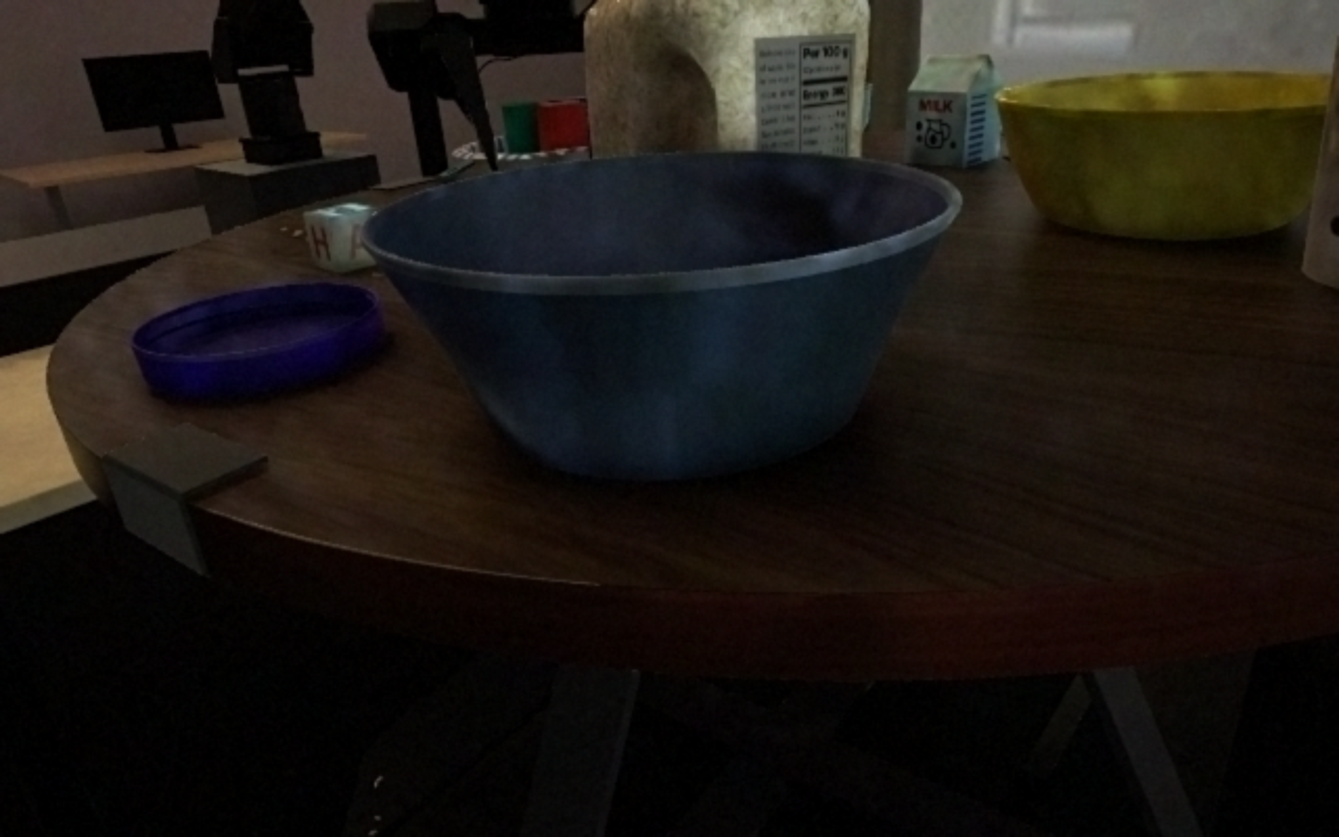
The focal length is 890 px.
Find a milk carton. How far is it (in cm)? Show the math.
Location: (938, 101)
Opposite edges: (952, 167), (957, 54)
Size in pixels = √((957 - 952)² + (167 - 54)²) = 113 px
Actual size ≈ 8.0 cm
Depth = focal length · actual size / size in pixels = 890 · 8.0 / 113 = 63.0 cm
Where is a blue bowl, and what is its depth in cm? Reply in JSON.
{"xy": [731, 360], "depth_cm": 21.5}
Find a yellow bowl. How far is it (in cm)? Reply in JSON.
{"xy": [1082, 149], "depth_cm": 42.4}
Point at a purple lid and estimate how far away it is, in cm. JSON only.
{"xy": [273, 333], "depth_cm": 38.5}
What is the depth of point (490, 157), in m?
0.523
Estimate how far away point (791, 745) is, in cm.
70.4
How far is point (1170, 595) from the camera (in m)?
0.195
